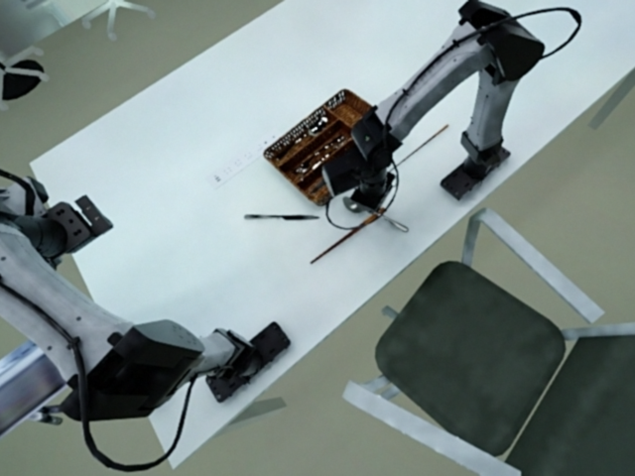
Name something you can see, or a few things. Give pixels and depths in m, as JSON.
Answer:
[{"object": "silver table knife", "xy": [246, 217], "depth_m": 0.916}, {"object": "chair", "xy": [596, 417], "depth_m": 0.631}, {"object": "brown wicker cutlery tray", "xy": [346, 109], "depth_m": 1.010}]

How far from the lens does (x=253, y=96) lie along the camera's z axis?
3.631 feet

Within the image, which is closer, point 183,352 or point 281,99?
point 183,352

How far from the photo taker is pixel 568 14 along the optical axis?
1.015 meters

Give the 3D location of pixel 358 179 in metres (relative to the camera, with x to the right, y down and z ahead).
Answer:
(0.080, -0.112, 0.621)

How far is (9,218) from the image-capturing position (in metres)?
0.389

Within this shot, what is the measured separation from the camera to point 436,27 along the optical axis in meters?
1.092

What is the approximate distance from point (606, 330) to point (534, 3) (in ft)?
3.498

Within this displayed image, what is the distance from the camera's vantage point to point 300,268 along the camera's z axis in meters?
0.835

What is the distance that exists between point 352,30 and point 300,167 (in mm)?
601

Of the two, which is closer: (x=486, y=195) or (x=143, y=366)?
(x=143, y=366)

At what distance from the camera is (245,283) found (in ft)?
2.774

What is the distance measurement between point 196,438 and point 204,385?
0.348 feet

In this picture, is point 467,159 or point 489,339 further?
point 489,339

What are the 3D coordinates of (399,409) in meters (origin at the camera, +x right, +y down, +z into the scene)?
(0.193, 0.400, 0.751)

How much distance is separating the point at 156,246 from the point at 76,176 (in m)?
0.428

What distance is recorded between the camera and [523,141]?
86.4cm

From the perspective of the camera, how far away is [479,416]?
87.0 centimetres
